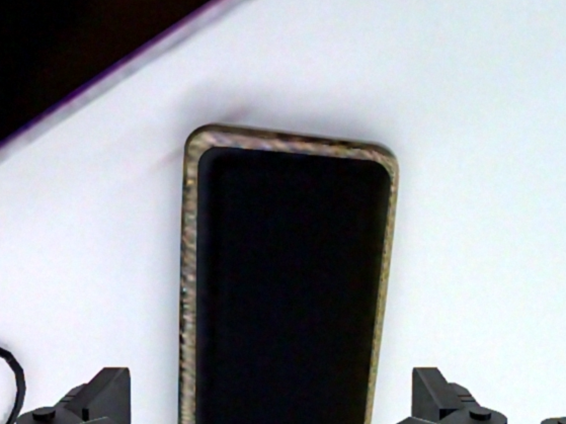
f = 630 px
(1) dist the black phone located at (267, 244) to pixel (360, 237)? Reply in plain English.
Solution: 3.2cm
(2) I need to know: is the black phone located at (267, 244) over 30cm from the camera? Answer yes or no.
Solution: no
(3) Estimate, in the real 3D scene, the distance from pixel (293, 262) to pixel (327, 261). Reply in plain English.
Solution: Approximately 1.2cm.
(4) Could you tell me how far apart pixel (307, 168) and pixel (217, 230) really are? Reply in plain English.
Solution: Roughly 3.8cm.
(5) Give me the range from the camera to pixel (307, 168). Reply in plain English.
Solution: 21.1cm or so.
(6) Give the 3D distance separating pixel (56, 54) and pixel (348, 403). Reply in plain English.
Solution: The distance is about 43.6cm.
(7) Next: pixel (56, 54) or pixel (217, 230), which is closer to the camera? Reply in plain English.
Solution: Pretty sure it's pixel (217, 230).
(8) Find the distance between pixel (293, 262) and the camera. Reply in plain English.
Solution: Looks like 22.0cm.
